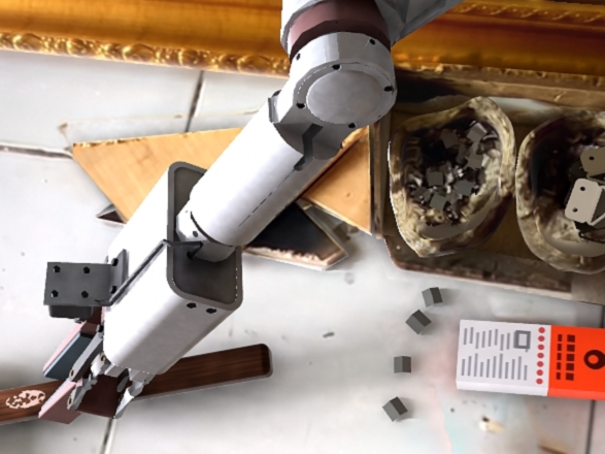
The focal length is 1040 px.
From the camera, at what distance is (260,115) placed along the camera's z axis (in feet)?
1.55

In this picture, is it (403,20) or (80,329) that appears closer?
(403,20)

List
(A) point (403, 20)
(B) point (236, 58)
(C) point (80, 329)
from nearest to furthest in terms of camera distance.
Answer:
(A) point (403, 20) < (C) point (80, 329) < (B) point (236, 58)

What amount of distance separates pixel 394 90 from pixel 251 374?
0.842 feet

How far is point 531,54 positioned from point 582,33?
1.34 inches

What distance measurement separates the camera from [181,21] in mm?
727

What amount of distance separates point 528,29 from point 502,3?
0.078 ft

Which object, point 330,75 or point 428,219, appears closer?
point 330,75

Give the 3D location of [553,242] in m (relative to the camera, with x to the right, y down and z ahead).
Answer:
(0.157, 0.010, 0.645)

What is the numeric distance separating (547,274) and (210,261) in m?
0.24

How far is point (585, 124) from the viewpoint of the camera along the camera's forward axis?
649 millimetres

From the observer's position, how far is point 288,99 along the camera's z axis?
459 mm

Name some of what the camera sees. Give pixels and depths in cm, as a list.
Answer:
- round container (546, 182): 66.1 cm
- rounded rectangular plate (603, 159): 64.8 cm
- black angular panel (286, 242): 70.1 cm
- wooden triangle (334, 190): 70.5 cm

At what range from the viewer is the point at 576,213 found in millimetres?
638

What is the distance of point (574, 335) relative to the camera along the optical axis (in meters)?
0.62

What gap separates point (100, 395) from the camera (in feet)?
1.99

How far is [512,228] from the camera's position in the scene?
67.8 centimetres

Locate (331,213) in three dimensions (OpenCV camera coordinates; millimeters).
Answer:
(19, -9, 699)
